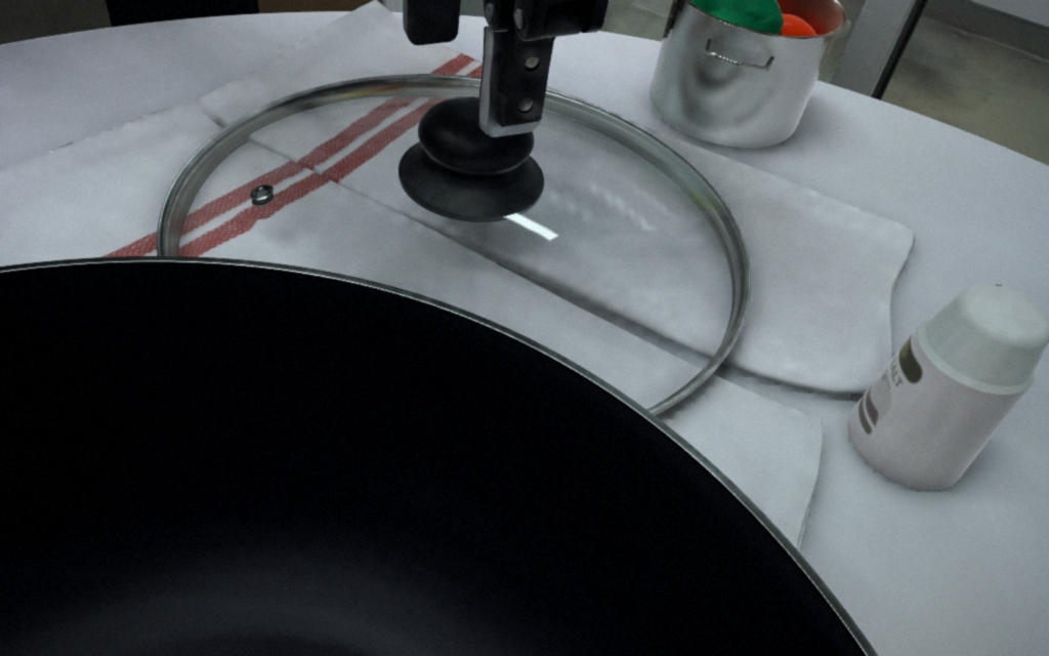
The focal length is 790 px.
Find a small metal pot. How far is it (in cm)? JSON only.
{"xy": [694, 67], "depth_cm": 41.8}
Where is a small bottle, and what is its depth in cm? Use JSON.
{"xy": [915, 420], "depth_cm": 26.5}
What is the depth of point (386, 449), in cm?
20.0
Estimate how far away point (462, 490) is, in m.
0.200
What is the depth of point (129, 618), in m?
0.208
